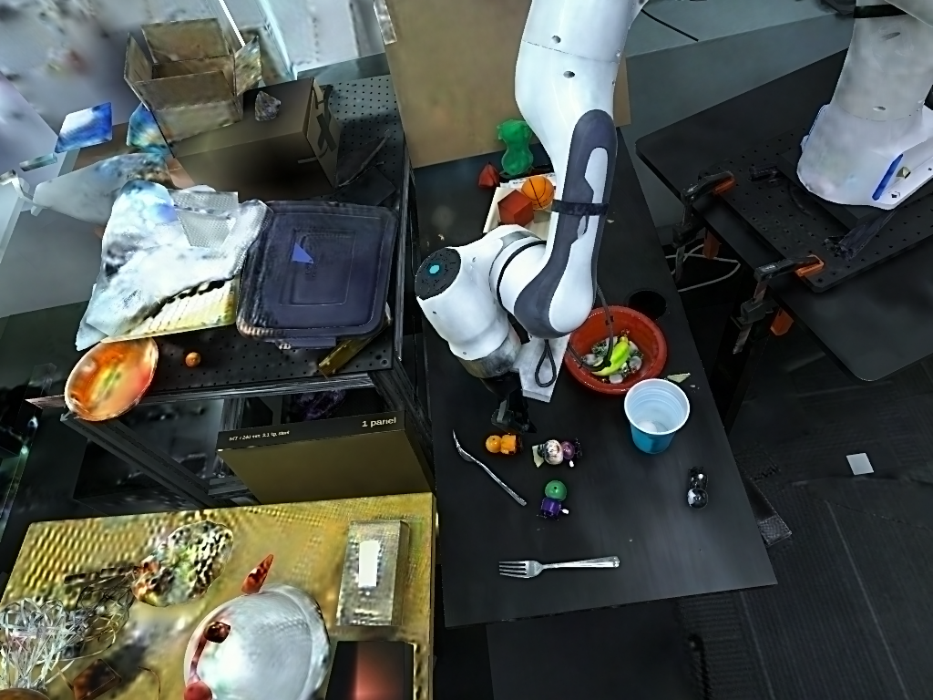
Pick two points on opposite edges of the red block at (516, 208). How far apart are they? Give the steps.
Actual span ≈ 7.1 cm
Edge pixels: (501, 221), (530, 199)
Span in the image = √((530 − 501)² + (221 − 199)²) = 36 px
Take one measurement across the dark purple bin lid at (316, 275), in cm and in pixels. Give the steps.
Actual span ≈ 28.2 cm
Edge pixels: (244, 265), (389, 286)
Span in the image = √((389 − 244)² + (286 − 265)²) = 147 px
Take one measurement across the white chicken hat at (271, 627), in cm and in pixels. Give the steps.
Actual span ≈ 18.4 cm
Edge pixels: (196, 627), (325, 627)
Span in the image = 325 − 196 = 129 px
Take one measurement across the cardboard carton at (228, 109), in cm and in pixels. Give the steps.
Actual span ≈ 34.7 cm
Edge pixels: (153, 115), (327, 103)
Span in the image = √((327 − 153)² + (115 − 103)²) = 174 px
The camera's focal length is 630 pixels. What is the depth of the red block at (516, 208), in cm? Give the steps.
Depth = focal length × actual span / span in the image = 630 × 7.1 / 36 = 124.2 cm
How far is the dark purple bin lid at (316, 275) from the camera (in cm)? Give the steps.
Depth = focal length × actual span / span in the image = 630 × 28.2 / 147 = 120.9 cm
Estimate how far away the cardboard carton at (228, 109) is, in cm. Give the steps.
Depth = focal length × actual span / span in the image = 630 × 34.7 / 174 = 125.6 cm
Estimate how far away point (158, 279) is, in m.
1.16
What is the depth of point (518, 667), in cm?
156.9
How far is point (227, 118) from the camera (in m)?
1.28
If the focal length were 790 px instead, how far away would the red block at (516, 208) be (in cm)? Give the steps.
Depth = focal length × actual span / span in the image = 790 × 7.1 / 36 = 155.8 cm
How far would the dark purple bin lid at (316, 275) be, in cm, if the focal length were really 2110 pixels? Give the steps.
Depth = focal length × actual span / span in the image = 2110 × 28.2 / 147 = 404.8 cm
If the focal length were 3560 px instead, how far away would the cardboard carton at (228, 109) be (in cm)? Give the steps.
Depth = focal length × actual span / span in the image = 3560 × 34.7 / 174 = 710.0 cm
